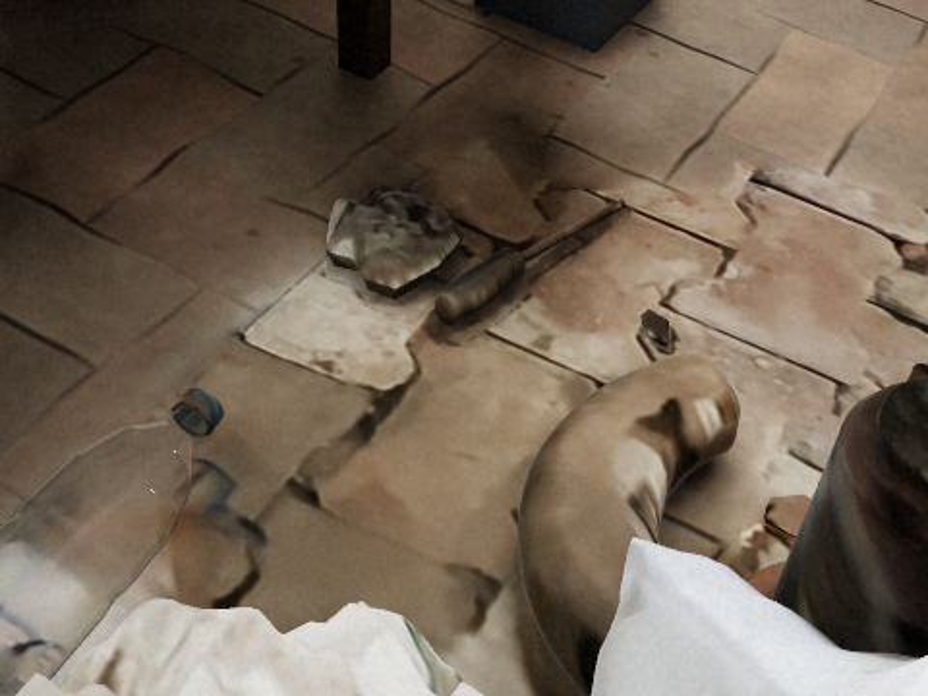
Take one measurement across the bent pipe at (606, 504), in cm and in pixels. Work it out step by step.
Actual span: about 9.7 cm
Edges: (531, 462), (658, 534)
Span in the image = sqrt((658 - 531)^2 + (534 - 462)^2) = 146 px
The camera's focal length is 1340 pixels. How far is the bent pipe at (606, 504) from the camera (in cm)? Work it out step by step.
Depth = focal length * actual span / span in the image = 1340 * 9.7 / 146 = 89.0 cm
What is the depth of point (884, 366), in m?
1.07
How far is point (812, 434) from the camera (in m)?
1.01
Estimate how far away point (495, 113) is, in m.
1.23
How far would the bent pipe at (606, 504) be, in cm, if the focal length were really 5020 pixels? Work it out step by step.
Depth = focal length * actual span / span in the image = 5020 * 9.7 / 146 = 333.5 cm
